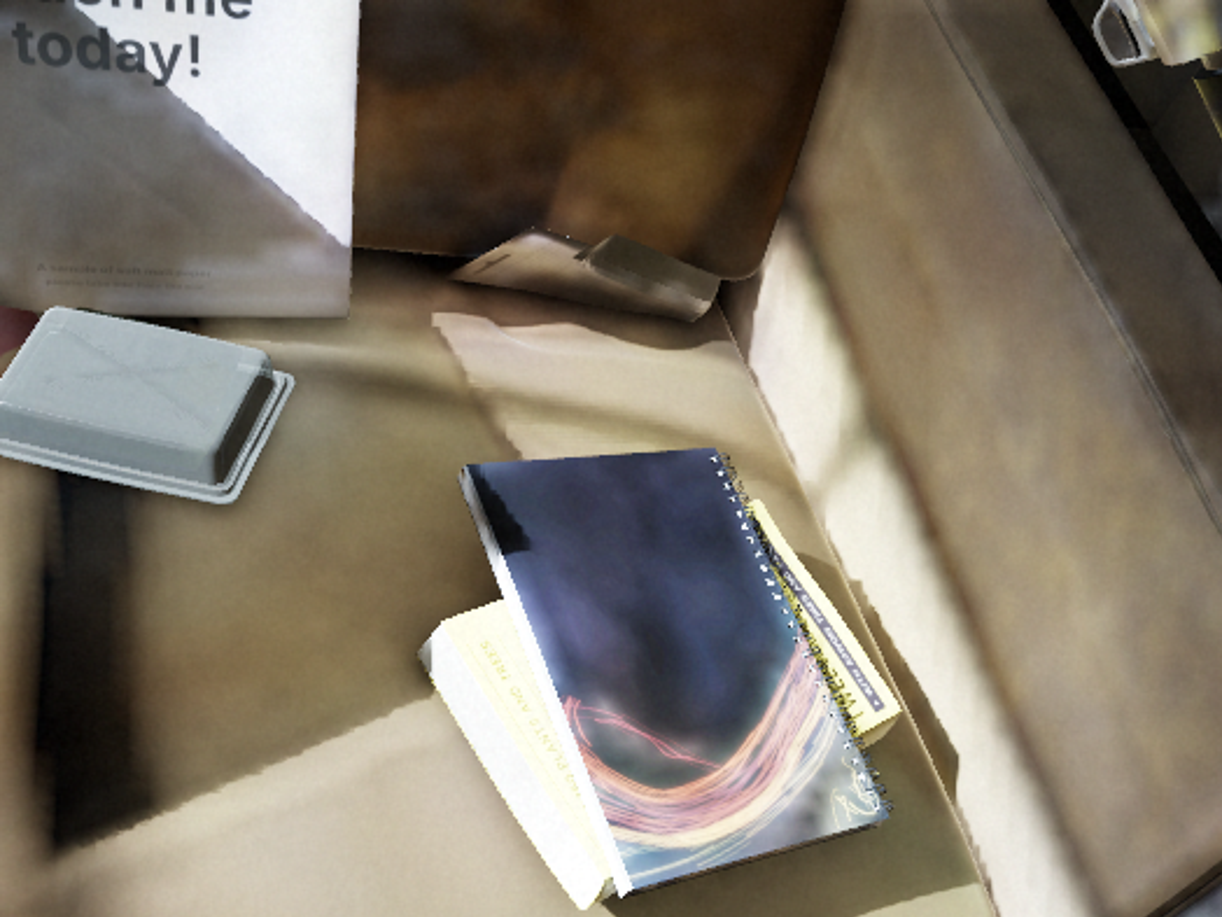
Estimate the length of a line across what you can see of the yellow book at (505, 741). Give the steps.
True span ≈ 13.0 cm
Edge pixels: (456, 616), (564, 890)
Apparent span = sqrt((564 - 456)^2 + (890 - 616)^2) = 295 px
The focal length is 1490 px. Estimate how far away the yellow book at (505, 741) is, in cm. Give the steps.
Depth = focal length * true span / apparent span = 1490 * 13.0 / 295 = 65.7 cm
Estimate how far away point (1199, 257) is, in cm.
79.5
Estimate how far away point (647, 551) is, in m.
0.726
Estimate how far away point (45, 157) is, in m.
0.750
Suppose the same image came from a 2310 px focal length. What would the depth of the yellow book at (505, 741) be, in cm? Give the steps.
Depth = focal length * true span / apparent span = 2310 * 13.0 / 295 = 101.8 cm
